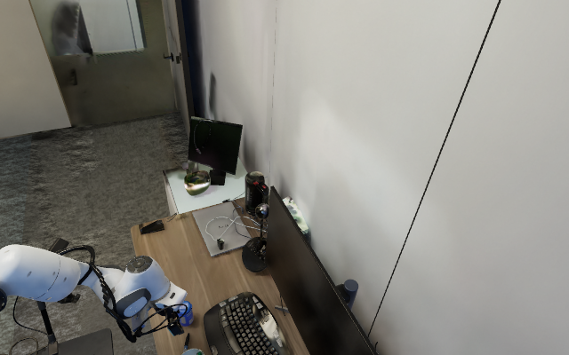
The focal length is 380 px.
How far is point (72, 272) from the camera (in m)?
0.903
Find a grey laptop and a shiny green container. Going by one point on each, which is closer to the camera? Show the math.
Grey laptop: at (216, 227), depth ≈ 183.8 cm
Shiny green container: at (192, 182), depth ≈ 224.9 cm
Comparison: 183.8 < 224.9
Closer to the camera: grey laptop
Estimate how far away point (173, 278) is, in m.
1.623
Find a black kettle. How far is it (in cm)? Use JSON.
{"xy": [254, 185], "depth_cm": 184.1}
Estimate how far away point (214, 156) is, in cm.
234.2
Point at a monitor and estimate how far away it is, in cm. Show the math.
Position in the image: (220, 147)
Opposite edges: (188, 148), (238, 156)
Span in the image = √((238 − 188)² + (156 − 148)²) = 51 px
Real span ≈ 30.2 cm
Depth = focal length × real span / span in the image = 380 × 30.2 / 51 = 225.0 cm
